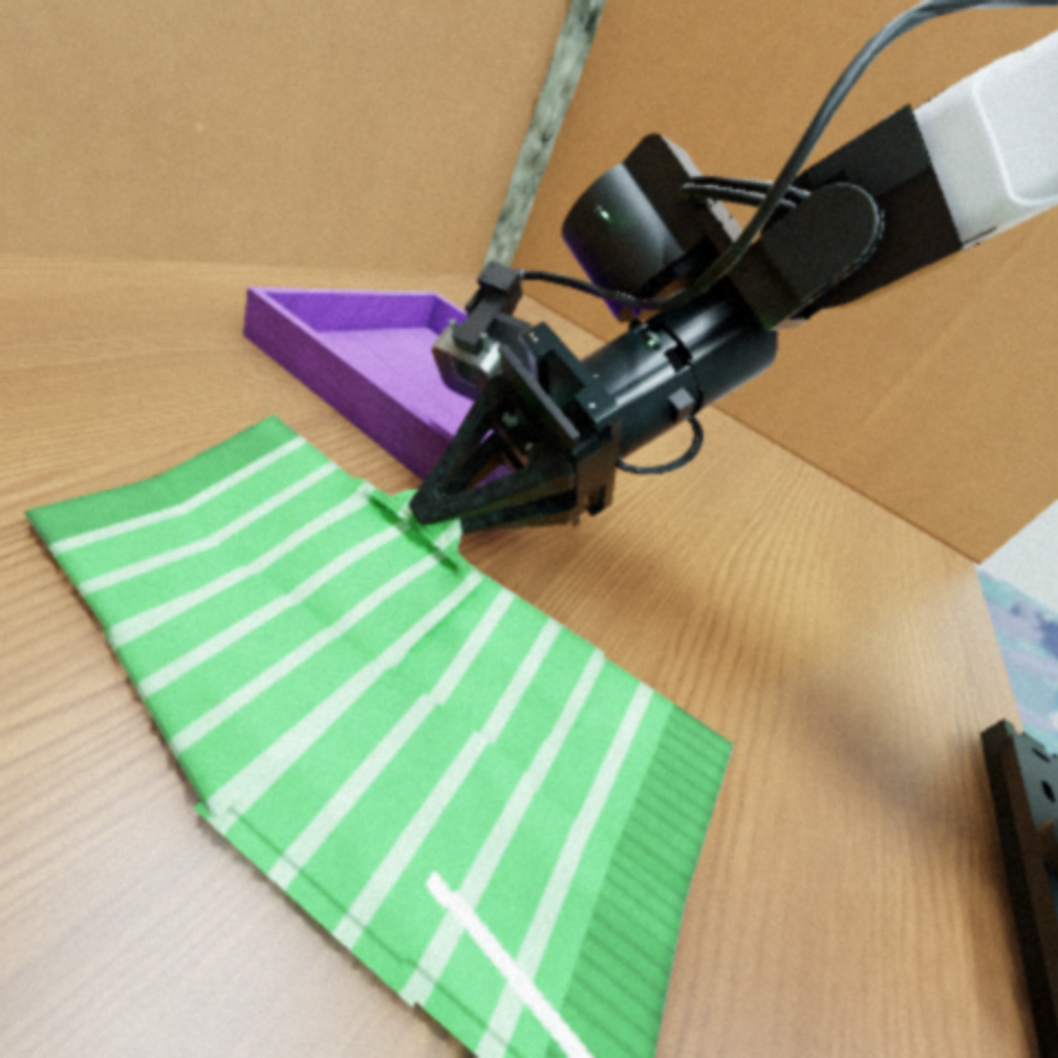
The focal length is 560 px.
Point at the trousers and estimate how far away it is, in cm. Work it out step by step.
Location: (234, 609)
Edge pixels: (103, 489), (674, 958)
Size in pixels = sqrt((674 - 103)**2 + (958 - 489)**2) = 739 px
True size ~ 30.4 cm
Distance = focal length * true size / size in pixels = 560 * 30.4 / 739 = 23.0 cm
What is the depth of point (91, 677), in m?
0.204
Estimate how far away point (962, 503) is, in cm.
66.9
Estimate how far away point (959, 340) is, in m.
0.622
